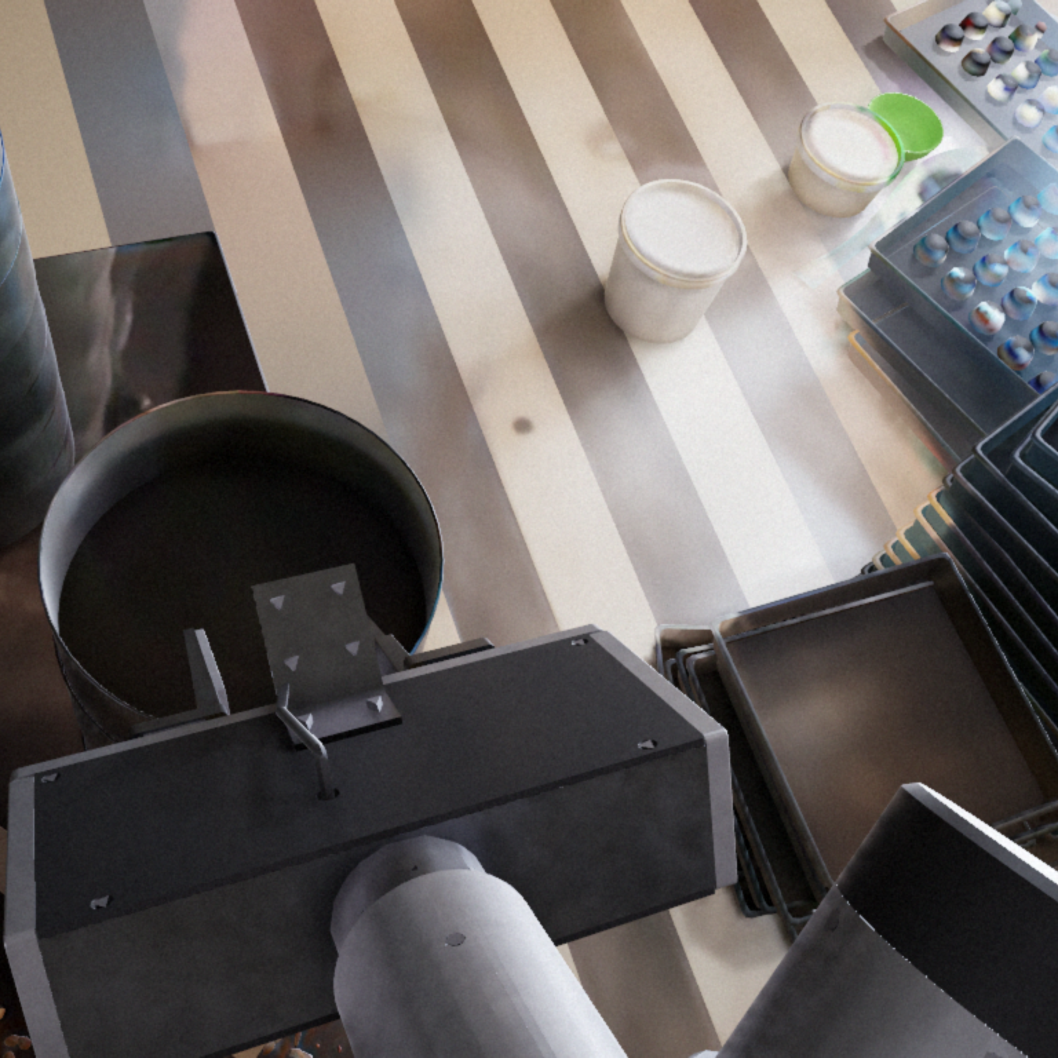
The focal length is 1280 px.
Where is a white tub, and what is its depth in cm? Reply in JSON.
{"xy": [668, 233], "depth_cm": 186.6}
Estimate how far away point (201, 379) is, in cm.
93.5
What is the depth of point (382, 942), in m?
0.242
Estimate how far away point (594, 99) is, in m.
2.201
